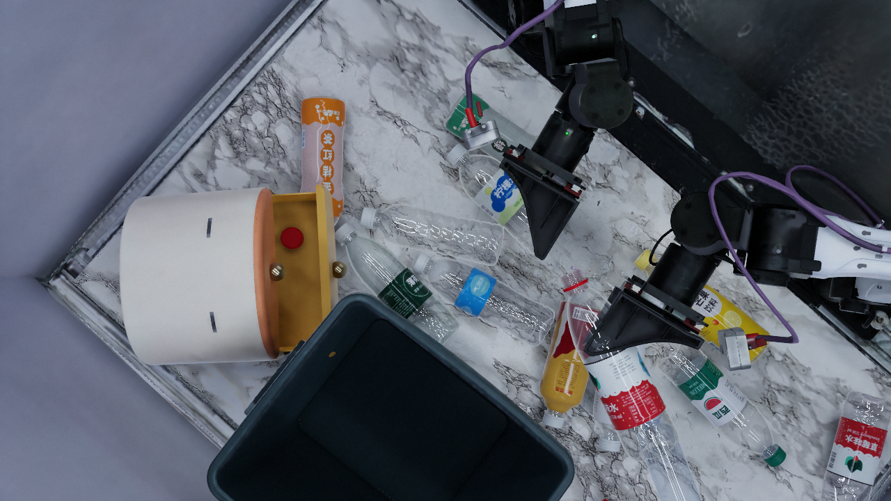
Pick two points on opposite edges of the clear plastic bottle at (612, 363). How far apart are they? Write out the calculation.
True size ≈ 22.4 cm
Endpoints: (567, 273), (659, 456)
Size in the image = sqrt((659 - 567)^2 + (456 - 273)^2) = 205 px
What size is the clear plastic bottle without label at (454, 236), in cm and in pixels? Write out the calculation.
True size ≈ 19.4 cm
Endpoints: (371, 218), (501, 246)
Size in the image = sqrt((501 - 371)^2 + (246 - 218)^2) = 133 px
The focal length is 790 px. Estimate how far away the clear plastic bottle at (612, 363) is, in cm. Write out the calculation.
Distance from the camera = focal length * true size / size in the image = 790 * 22.4 / 205 = 86.3 cm
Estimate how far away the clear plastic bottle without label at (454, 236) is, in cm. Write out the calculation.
Distance from the camera = focal length * true size / size in the image = 790 * 19.4 / 133 = 115.2 cm
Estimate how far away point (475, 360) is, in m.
1.20
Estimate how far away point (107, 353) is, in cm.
117.3
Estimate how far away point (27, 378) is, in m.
0.91
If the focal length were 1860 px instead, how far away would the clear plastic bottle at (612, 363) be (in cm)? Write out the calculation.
Distance from the camera = focal length * true size / size in the image = 1860 * 22.4 / 205 = 203.2 cm
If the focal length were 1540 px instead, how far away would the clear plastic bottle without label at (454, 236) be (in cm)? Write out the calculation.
Distance from the camera = focal length * true size / size in the image = 1540 * 19.4 / 133 = 224.6 cm
